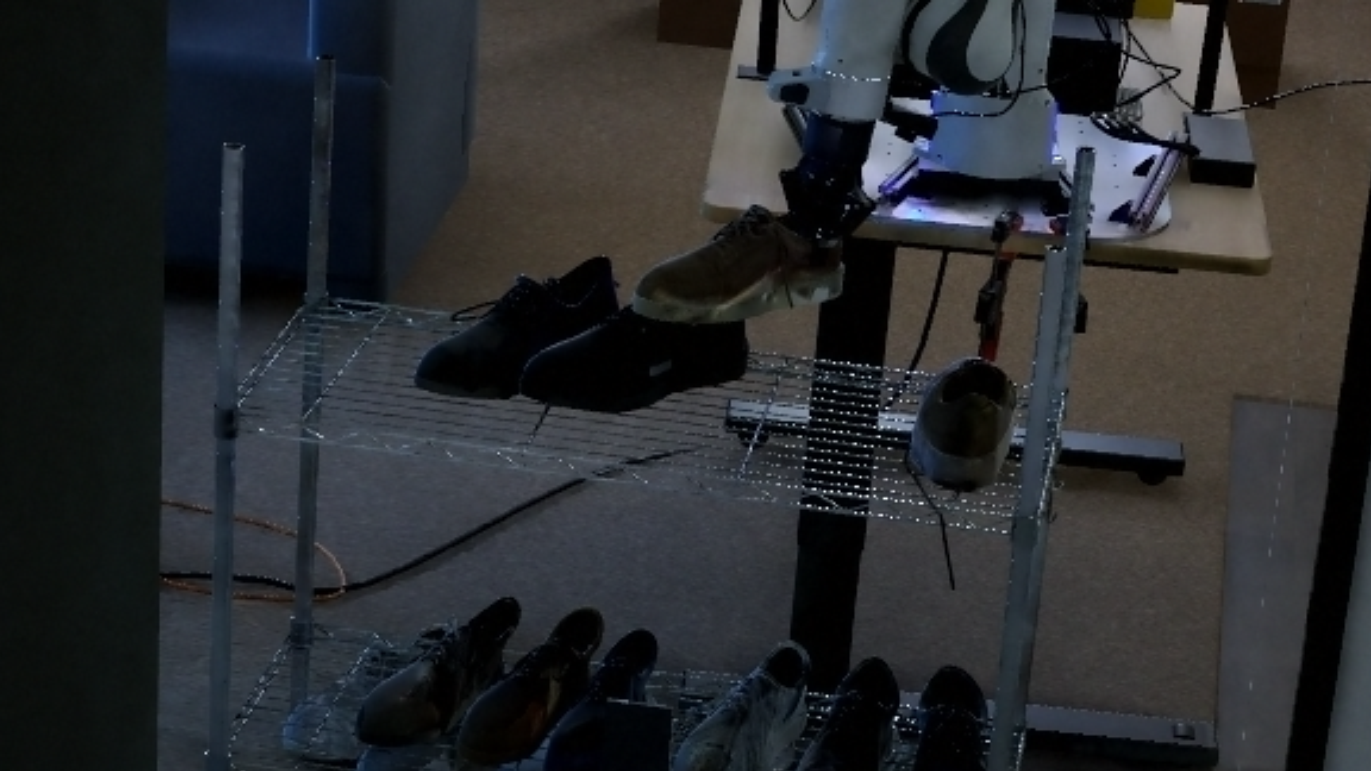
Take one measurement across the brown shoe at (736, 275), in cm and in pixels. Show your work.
True size ≈ 10.7 cm
Edge pixels: (725, 225), (747, 318)
Size in pixels = √((747 − 725)² + (318 − 225)²) = 96 px
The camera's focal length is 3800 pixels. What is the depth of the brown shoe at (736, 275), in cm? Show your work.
Distance = focal length × true size ÷ size in pixels = 3800 × 10.7 ÷ 96 = 423.5 cm
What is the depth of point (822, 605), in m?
4.801
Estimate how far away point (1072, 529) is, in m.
5.551
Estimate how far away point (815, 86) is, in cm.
417.0
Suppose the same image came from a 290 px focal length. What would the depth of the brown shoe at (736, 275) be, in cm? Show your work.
Distance = focal length × true size ÷ size in pixels = 290 × 10.7 ÷ 96 = 32.3 cm
